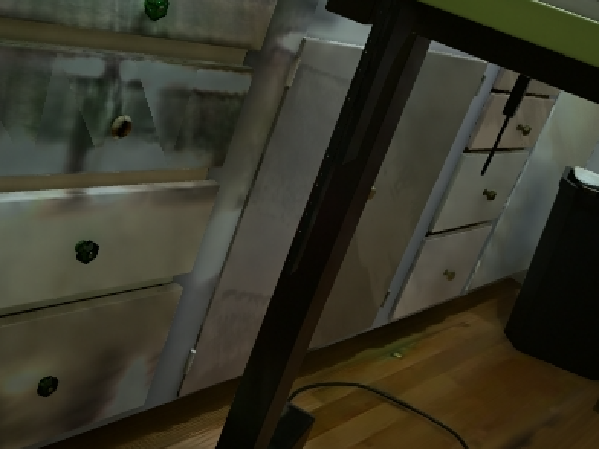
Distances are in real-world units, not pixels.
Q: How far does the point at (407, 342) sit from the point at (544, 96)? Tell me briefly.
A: Roughly 0.74m in a straight line.
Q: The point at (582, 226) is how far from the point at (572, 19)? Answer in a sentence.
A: It comes to 1.68m.
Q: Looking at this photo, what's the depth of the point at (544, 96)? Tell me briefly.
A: Close to 2.11m.
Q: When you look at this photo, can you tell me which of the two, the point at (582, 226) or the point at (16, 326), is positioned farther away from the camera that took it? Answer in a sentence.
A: The farther one is the point at (582, 226).
